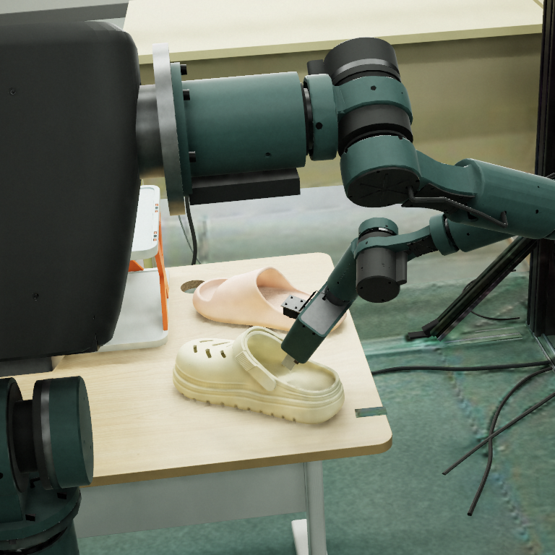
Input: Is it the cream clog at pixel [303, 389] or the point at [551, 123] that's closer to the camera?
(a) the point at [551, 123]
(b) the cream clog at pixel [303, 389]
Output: b
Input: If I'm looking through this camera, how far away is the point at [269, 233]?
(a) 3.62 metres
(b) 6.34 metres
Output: a
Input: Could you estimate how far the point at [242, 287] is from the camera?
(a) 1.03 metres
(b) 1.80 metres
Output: b
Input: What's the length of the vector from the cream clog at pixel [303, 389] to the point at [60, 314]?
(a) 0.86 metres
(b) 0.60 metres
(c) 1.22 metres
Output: b
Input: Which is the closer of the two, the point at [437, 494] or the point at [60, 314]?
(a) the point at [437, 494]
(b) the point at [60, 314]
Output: b
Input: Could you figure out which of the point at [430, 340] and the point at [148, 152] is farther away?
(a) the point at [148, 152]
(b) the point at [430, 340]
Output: b
